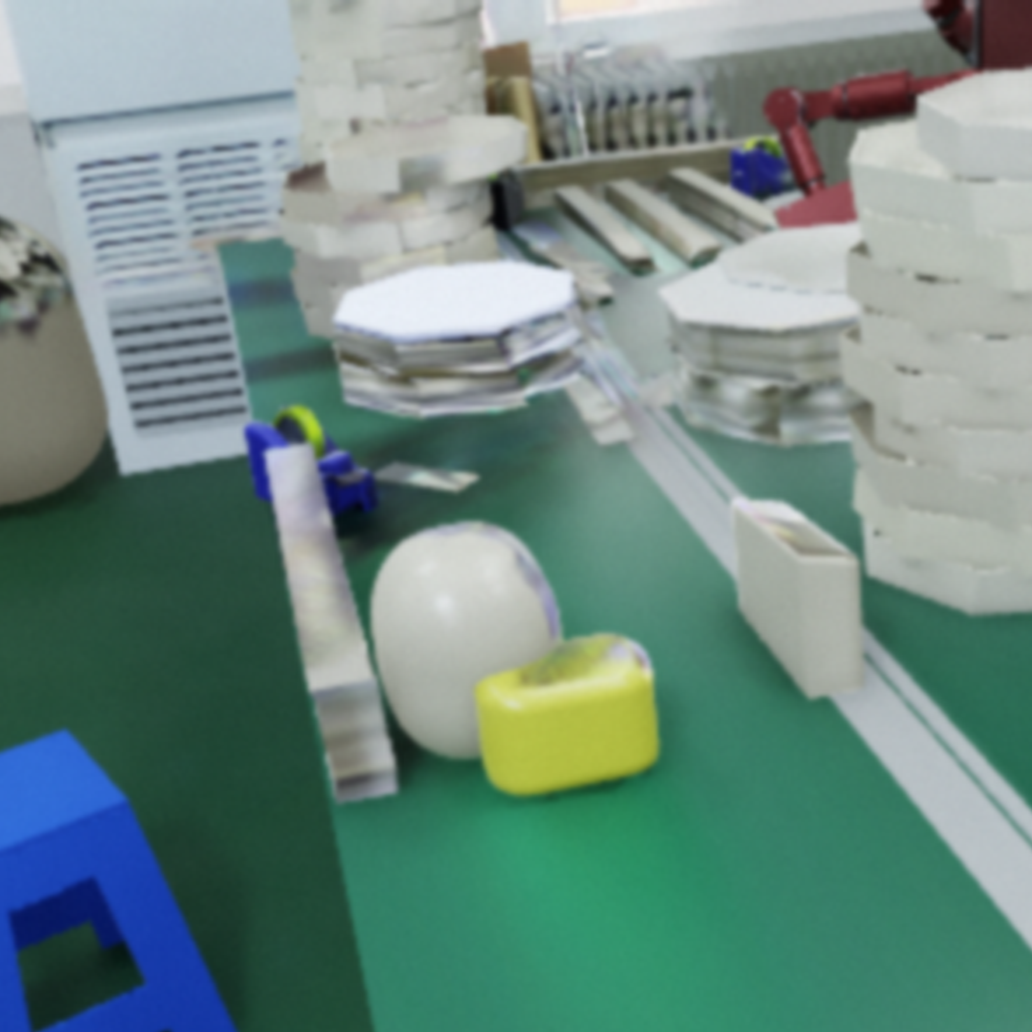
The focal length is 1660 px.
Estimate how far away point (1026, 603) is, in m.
1.72
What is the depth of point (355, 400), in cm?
244.0
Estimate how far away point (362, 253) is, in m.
2.66
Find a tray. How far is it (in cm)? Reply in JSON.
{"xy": [460, 134], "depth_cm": 289.3}
